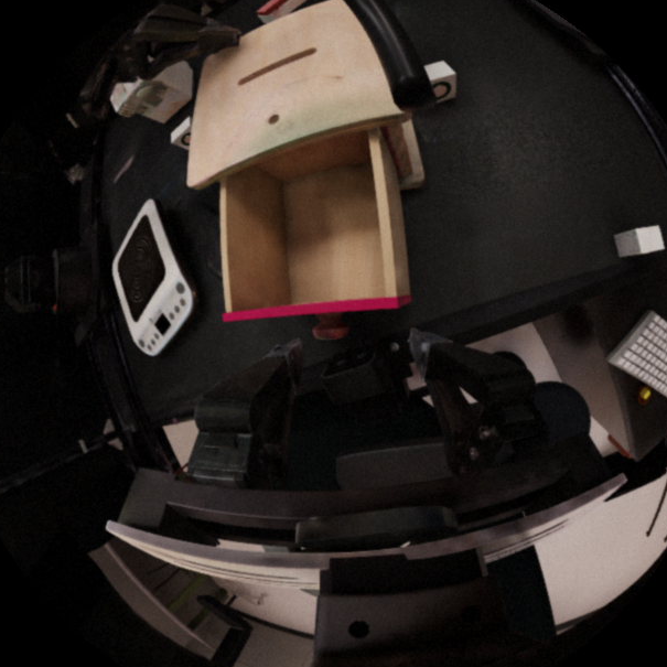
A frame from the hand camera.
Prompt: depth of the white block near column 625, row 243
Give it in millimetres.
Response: 121 millimetres

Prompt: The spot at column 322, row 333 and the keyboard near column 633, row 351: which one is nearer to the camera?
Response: the spot at column 322, row 333

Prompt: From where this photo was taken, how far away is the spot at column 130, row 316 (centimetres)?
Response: 31.3 centimetres

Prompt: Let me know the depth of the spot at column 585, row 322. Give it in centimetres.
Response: 38.5 centimetres

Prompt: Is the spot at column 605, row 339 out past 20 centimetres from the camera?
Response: yes

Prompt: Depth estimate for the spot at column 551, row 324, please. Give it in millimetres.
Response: 597 millimetres

